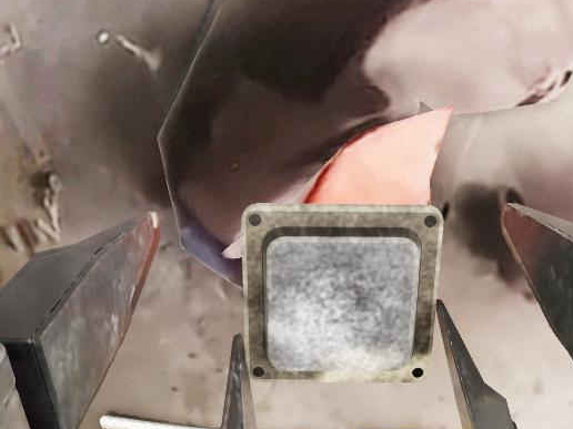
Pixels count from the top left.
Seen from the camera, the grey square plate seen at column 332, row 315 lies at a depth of 0.171 metres.
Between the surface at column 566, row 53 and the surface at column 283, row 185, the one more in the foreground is the surface at column 566, row 53.
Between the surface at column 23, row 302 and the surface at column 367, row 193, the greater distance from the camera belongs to the surface at column 367, row 193.
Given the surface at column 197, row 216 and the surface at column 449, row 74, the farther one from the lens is the surface at column 197, row 216.
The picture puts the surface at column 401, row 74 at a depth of 0.263 metres.
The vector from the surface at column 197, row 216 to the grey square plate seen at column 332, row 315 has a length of 0.147 metres.
